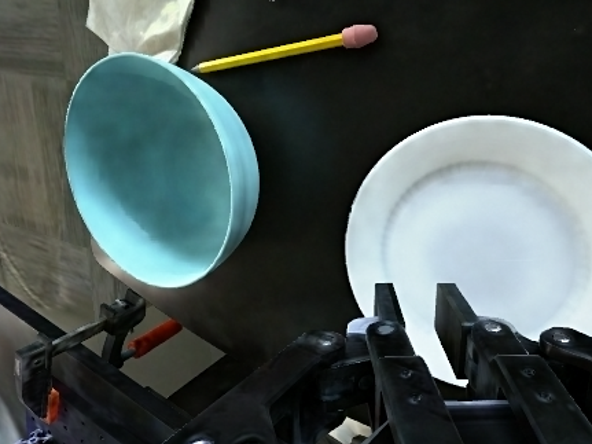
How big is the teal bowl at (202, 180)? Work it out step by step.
Physical span ≈ 17.4 cm
Edges: (75, 86), (236, 247)
Apparent span = √((236 − 75)² + (247 − 86)²) = 228 px
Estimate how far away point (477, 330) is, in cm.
12.5
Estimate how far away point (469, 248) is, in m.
0.283
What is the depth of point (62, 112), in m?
1.456
